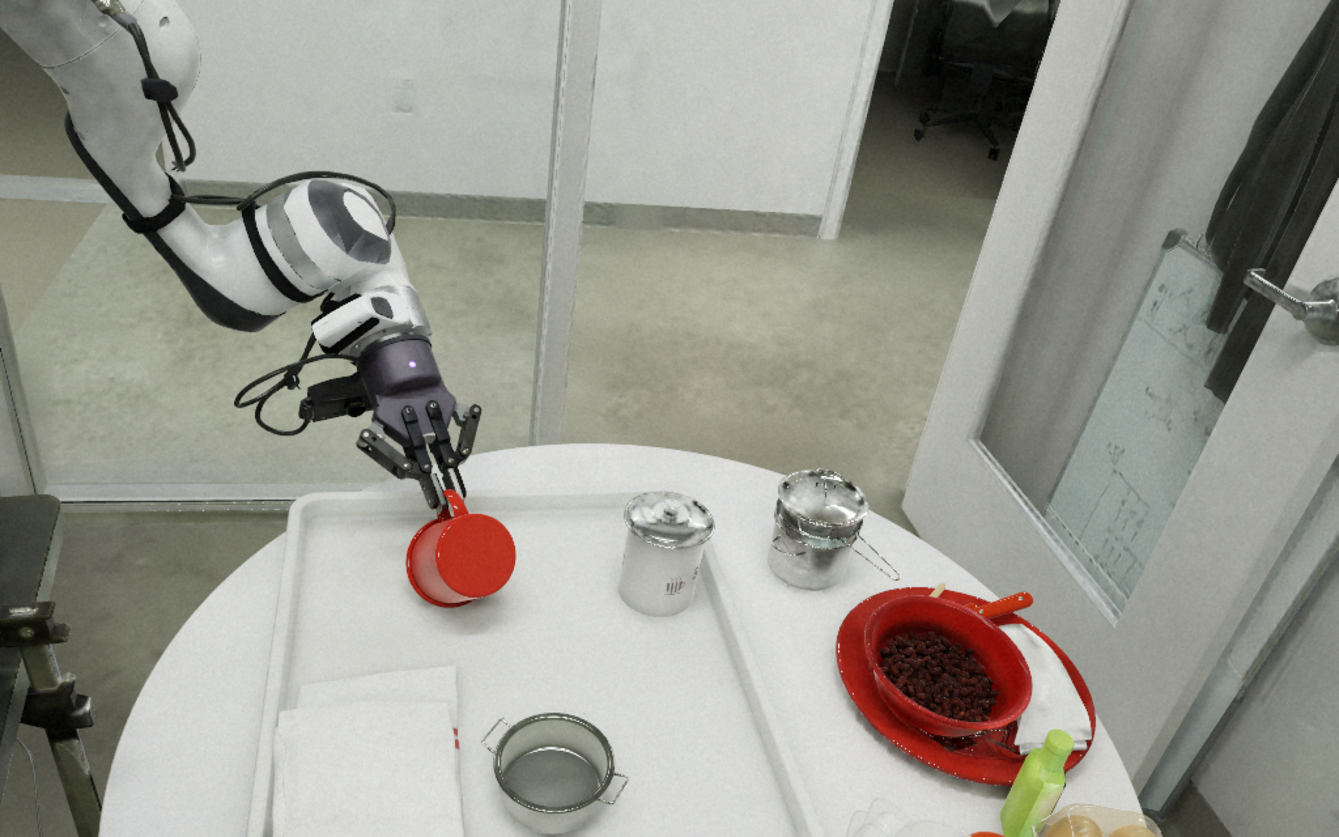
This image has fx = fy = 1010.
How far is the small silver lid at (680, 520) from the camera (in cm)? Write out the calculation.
True size ≈ 9.1 cm
Edges: (625, 520), (713, 520)
Size in the image = 713 − 625 = 88 px
Distance from the camera = focal length × true size / size in the image = 1010 × 9.1 / 88 = 104.4 cm
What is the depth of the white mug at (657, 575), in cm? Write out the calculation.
True size ≈ 7.9 cm
Edges: (620, 568), (695, 583)
Size in the image = √((695 − 620)² + (583 − 568)²) = 76 px
Distance from the camera = focal length × true size / size in the image = 1010 × 7.9 / 76 = 105.0 cm
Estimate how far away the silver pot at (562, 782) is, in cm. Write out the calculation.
True size ≈ 9.8 cm
Edges: (499, 795), (605, 735)
Size in the image = √((605 − 499)² + (795 − 735)²) = 122 px
Distance from the camera = focal length × true size / size in the image = 1010 × 9.8 / 122 = 81.1 cm
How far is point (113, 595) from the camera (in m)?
1.96
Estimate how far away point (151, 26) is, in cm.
75.7
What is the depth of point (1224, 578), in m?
1.54
